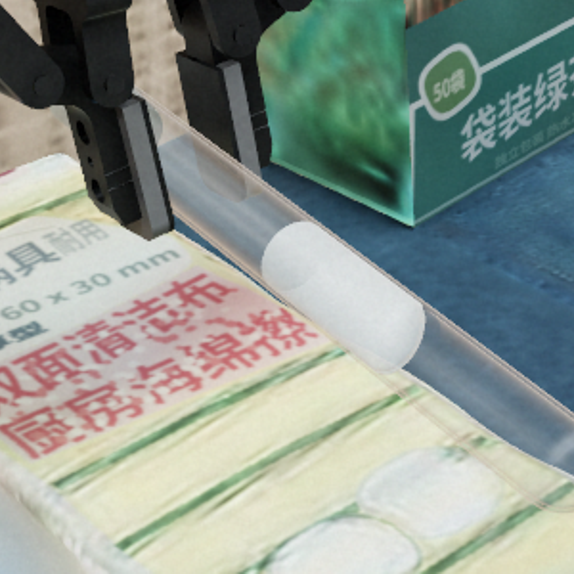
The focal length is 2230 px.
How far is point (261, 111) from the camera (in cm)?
57.2
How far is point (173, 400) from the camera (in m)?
0.598
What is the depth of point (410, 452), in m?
0.575
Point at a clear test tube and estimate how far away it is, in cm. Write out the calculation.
Position in the image: (259, 238)
Endpoints: (329, 340), (382, 269)
Size in the image = sqrt((382 - 329)^2 + (340 - 269)^2) = 89 px
Actual size ≈ 2.0 cm
Depth = focal length * actual size / size in the image = 2230 * 2.0 / 89 = 50.1 cm
